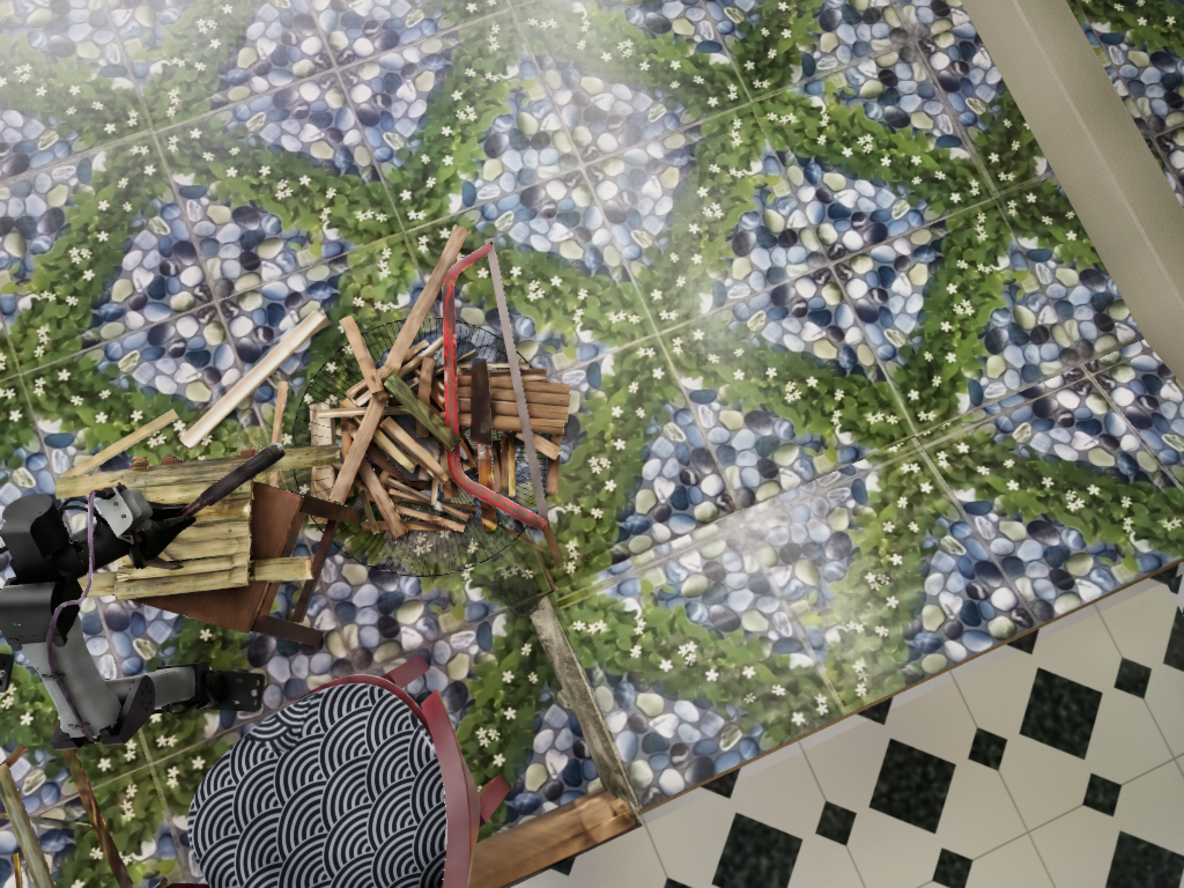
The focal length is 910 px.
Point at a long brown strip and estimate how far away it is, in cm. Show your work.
Position in the image: (349, 474)
Endpoints: (333, 500), (459, 225)
Size in pixels = √((459 - 333)² + (500 - 225)²) = 302 px
True size ≈ 59.6 cm
Distance = focal length · true size / size in pixels = 910 · 59.6 / 302 = 179.6 cm
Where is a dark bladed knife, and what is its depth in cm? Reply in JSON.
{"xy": [485, 430], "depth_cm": 174.5}
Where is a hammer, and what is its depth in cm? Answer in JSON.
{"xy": [274, 452], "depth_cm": 132.3}
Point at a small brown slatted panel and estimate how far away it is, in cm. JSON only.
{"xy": [550, 408], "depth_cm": 174.6}
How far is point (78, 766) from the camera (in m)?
1.434
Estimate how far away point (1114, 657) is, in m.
1.649
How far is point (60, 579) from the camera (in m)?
1.151
